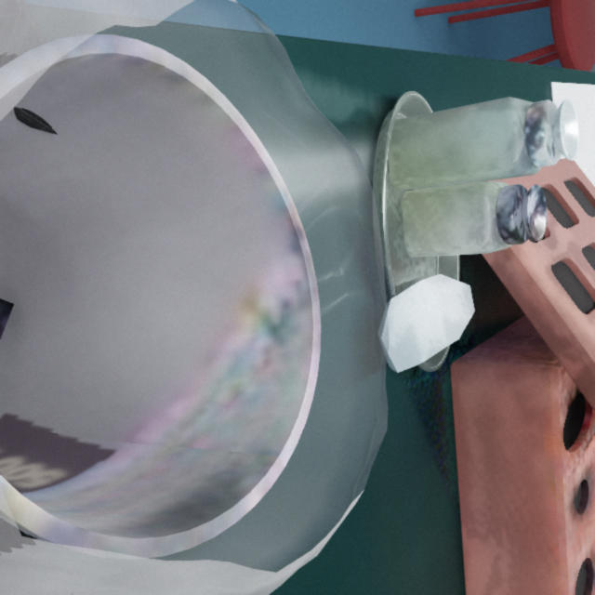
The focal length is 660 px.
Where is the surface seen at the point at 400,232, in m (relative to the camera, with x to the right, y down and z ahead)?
(0.077, -0.048, 0.494)

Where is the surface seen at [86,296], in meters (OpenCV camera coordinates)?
(-0.067, 0.000, 0.211)

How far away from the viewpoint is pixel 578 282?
58.2 cm

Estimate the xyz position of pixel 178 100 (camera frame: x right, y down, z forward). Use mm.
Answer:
(-27, -45, 152)

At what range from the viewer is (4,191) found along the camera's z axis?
183mm

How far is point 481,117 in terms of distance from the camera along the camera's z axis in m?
0.429

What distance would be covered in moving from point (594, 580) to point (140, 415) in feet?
1.766

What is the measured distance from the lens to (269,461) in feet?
0.500

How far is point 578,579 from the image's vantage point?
0.562 meters

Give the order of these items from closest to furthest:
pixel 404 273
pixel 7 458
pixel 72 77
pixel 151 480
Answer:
pixel 72 77 → pixel 151 480 → pixel 7 458 → pixel 404 273

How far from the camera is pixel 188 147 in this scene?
0.164m

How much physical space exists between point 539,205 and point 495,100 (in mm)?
85

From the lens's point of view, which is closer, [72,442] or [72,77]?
[72,77]

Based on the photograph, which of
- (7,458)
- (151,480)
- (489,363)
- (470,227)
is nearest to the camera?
(151,480)

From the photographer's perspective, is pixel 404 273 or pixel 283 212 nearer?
pixel 283 212

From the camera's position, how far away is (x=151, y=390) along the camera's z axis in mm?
194

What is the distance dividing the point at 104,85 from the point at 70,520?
91 millimetres

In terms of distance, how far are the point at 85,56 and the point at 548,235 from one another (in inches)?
21.00

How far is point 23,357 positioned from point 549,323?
40.5 cm

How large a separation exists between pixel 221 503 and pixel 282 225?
7.1 centimetres

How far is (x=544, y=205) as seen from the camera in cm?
46.6

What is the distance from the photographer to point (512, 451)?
1.756ft

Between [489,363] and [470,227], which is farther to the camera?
[489,363]
